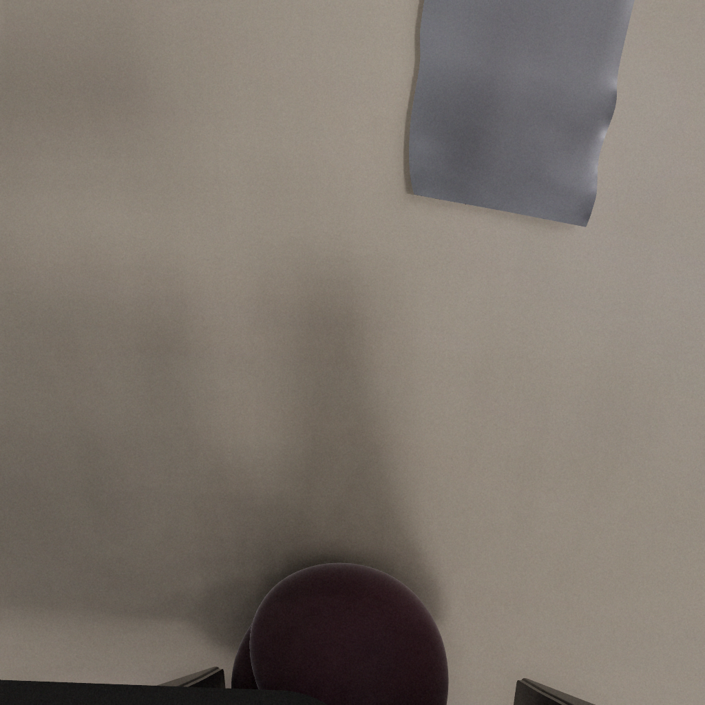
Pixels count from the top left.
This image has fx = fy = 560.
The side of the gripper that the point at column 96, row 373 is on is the left.
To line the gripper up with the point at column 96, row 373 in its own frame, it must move 7.7 cm up.
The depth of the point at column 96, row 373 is 14.2 cm.
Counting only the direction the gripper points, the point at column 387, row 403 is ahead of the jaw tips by 2.6 cm.
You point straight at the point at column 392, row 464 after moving 0.6 cm right and 5.0 cm up.
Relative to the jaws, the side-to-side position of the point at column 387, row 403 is 0.4 cm right.
